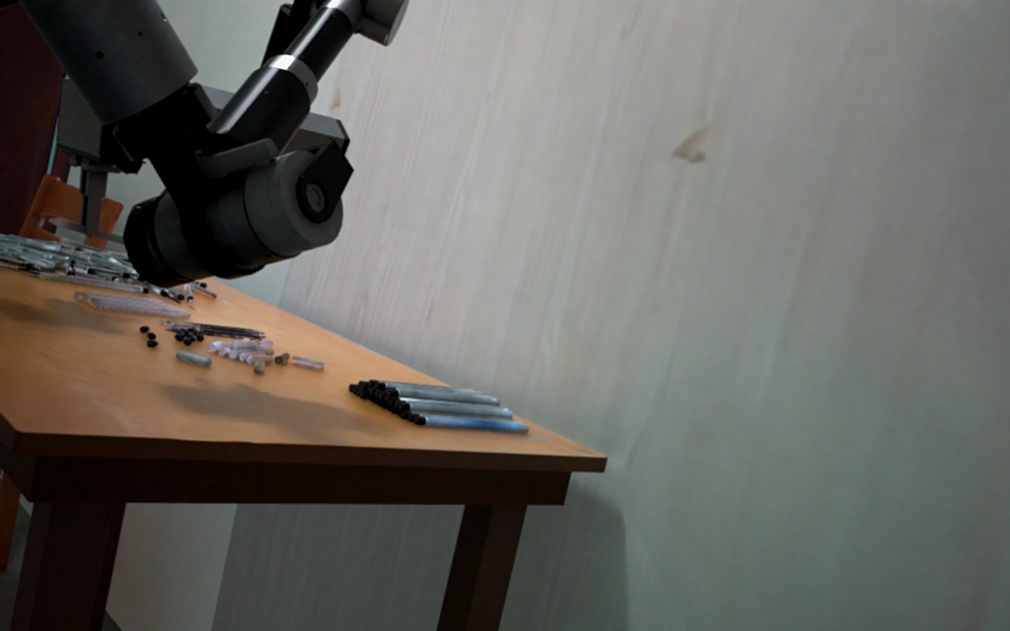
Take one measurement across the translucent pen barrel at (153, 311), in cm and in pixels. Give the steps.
True size ~ 12.5 cm
Opposite edges: (96, 305), (191, 315)
Size in the image = sqrt((191 - 96)**2 + (315 - 305)**2) = 96 px
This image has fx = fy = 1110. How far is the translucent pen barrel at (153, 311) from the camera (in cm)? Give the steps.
Distance = focal length * true size / size in the image = 1110 * 12.5 / 96 = 144.5 cm
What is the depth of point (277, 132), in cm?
81.2
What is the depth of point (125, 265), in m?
1.600
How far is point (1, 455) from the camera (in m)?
0.901
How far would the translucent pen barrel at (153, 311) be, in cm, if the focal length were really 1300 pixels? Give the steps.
Distance = focal length * true size / size in the image = 1300 * 12.5 / 96 = 169.3 cm
